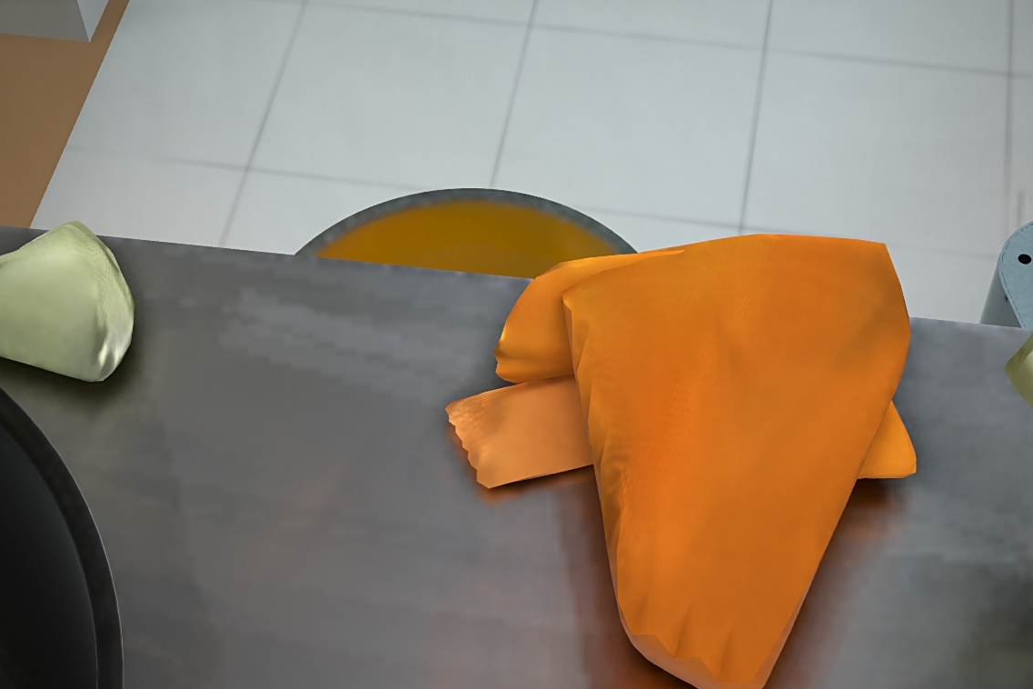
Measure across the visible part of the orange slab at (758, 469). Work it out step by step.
True span ≈ 5.5 cm
Endpoints: (599, 497), (869, 450)
Span in pixels = √((869 − 599)² + (497 − 450)²) = 274 px
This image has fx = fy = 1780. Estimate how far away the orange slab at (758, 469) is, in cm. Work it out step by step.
Depth = focal length × true span / span in pixels = 1780 × 5.5 / 274 = 35.7 cm
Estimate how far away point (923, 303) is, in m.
2.07
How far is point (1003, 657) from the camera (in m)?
0.36
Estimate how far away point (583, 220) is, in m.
0.85
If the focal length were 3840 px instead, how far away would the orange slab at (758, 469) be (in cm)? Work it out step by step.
Depth = focal length × true span / span in pixels = 3840 × 5.5 / 274 = 77.1 cm
